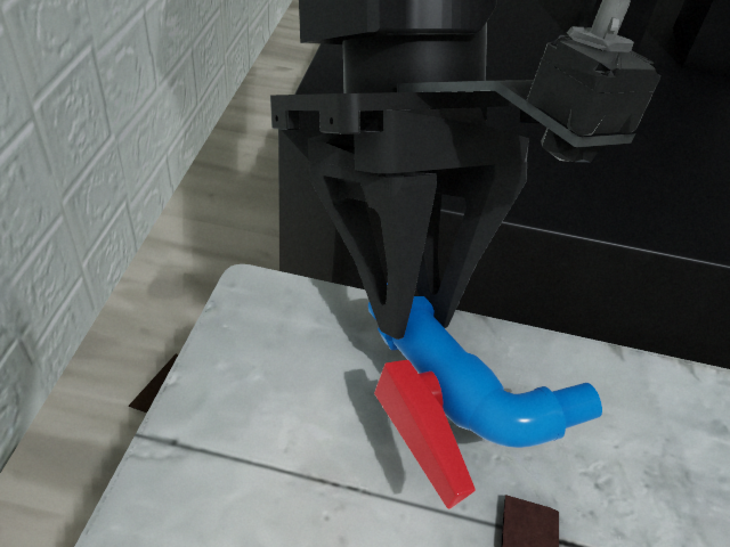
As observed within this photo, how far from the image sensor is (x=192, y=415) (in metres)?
0.312

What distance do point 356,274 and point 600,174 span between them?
197 millimetres

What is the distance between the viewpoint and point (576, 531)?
0.950 feet

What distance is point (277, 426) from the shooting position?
0.312 meters

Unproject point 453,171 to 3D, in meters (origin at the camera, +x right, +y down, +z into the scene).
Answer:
(0.037, -0.042, 0.289)

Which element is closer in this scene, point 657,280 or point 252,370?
point 252,370

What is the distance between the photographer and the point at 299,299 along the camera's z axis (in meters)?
0.364

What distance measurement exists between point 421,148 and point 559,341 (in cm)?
15.8

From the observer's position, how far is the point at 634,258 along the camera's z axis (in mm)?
469

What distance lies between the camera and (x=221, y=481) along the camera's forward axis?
29.2 cm

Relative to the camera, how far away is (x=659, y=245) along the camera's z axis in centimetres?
46.7

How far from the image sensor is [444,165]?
254 millimetres

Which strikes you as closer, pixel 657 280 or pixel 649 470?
pixel 649 470

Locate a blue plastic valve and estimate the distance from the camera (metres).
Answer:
(439,369), 0.276 metres

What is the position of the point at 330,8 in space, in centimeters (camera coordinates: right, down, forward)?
(-1.3, -9.7, 25.4)

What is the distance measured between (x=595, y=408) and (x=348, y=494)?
0.352 feet

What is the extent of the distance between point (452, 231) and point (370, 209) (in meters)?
0.060

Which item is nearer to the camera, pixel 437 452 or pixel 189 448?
pixel 437 452
